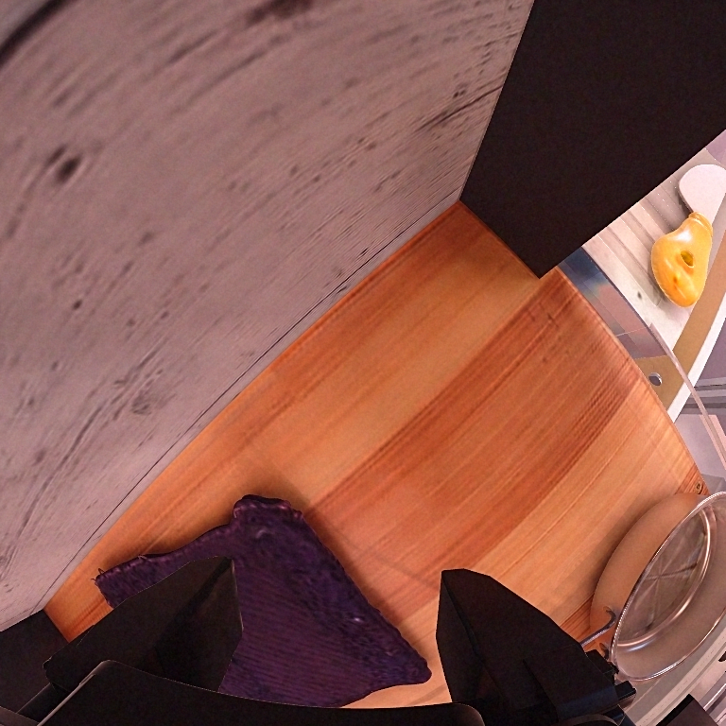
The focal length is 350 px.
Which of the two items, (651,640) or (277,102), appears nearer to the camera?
(277,102)

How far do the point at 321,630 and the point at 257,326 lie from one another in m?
0.109

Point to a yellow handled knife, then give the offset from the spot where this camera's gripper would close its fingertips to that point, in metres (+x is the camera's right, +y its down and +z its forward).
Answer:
(688, 276), offset (0.125, -0.093, 0.015)

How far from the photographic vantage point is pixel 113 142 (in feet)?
0.078

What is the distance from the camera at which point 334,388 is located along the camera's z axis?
12.3 cm

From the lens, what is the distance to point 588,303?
0.123 metres

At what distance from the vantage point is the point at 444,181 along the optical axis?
0.100 metres

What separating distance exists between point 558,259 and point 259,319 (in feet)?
0.324

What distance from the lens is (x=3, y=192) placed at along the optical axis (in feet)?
0.056

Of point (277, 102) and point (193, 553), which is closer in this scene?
point (277, 102)

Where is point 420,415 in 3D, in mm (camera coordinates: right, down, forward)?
(20, 18, 121)

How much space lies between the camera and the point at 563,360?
121 mm

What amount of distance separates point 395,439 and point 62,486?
104 mm

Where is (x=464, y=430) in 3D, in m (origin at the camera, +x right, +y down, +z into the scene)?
(0.036, 0.024, 0.120)

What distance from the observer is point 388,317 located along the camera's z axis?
0.125 m

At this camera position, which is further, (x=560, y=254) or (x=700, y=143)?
(x=560, y=254)

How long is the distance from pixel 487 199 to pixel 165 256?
0.365 feet

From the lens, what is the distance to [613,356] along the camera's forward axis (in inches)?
4.74
